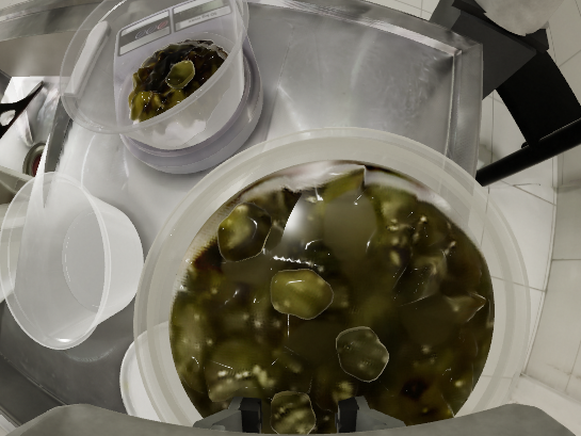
What's the camera's distance to the spot at pixel (204,278)? (in mm)
=> About 147mm
Along the viewing direction, how far away is the clear round container at (105,45)? (in mm)
=> About 213mm
Quick one: the empty translucent tub at (49,262) nearer the lens than the pickle slice at (231,236)? Return a boolean.
=> False
Could you work out the distance between the empty translucent tub at (49,262) and the pickle slice at (231,236)? (in mm)
=> About 294mm
